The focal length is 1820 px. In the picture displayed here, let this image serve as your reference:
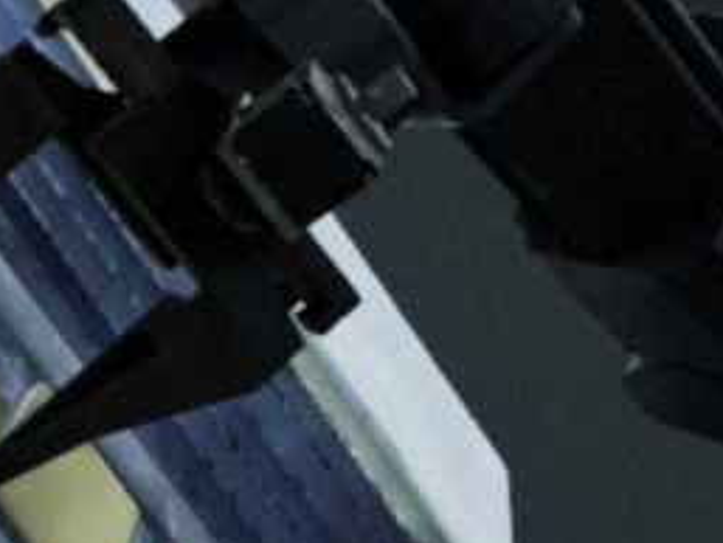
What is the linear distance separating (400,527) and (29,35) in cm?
27.7

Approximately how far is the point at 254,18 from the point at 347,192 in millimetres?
84

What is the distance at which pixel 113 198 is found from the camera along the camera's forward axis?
0.472 metres

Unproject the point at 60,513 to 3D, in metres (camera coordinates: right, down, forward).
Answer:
(-0.088, 0.070, 0.531)

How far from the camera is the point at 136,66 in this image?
437mm

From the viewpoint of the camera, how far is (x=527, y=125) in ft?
1.829

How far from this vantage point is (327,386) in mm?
818

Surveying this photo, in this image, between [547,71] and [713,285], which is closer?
[547,71]

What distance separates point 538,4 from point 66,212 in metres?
0.399

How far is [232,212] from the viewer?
0.374 metres

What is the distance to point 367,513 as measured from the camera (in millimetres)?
828

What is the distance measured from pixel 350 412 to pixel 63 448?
38.3 cm

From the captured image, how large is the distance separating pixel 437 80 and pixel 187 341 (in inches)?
3.53

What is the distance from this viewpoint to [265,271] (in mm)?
441

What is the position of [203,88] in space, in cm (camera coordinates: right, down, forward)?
(-3.7, -4.3, 42.1)

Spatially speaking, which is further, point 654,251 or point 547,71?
point 654,251

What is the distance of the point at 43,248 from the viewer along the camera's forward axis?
816mm

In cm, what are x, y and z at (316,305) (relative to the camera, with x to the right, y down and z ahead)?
(-1.1, 0.8, 45.3)

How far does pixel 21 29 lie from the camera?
802mm

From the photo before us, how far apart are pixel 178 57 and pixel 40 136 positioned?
0.044 metres
